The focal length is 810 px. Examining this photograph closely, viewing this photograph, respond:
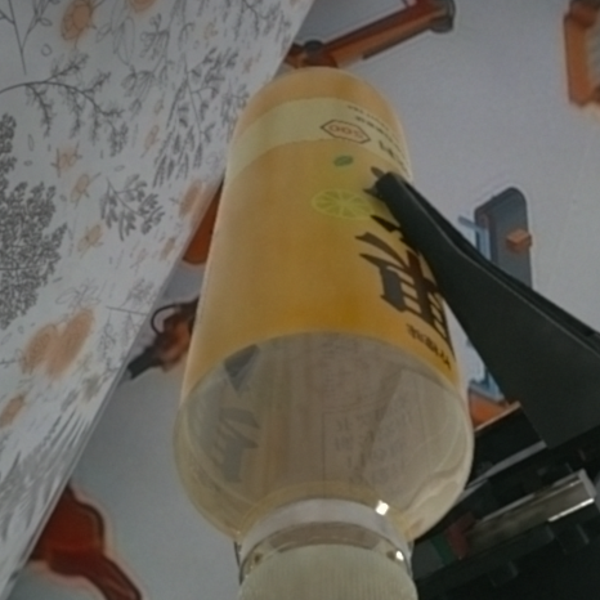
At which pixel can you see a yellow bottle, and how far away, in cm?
[296, 461], 14.6 cm

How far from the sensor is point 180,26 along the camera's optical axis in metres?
0.420

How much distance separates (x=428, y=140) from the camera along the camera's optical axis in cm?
68.9

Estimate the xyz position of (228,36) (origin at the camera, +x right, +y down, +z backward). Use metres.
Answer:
(-0.042, -0.157, -0.492)

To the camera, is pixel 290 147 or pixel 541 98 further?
pixel 541 98

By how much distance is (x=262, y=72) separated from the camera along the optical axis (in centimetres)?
59.1

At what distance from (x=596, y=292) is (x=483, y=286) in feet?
1.687

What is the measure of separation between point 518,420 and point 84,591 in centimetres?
46.6

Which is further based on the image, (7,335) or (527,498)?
(7,335)

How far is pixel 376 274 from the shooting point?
173 mm

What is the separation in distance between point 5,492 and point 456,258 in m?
0.396

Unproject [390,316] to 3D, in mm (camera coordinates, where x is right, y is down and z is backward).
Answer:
(18, 3, -161)

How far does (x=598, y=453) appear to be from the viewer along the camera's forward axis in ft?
0.848

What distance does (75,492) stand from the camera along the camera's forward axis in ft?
2.199

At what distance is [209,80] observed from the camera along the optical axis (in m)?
0.496

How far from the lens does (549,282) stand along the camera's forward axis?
668 mm

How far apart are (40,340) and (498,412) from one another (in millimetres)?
379

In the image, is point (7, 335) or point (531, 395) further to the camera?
point (7, 335)
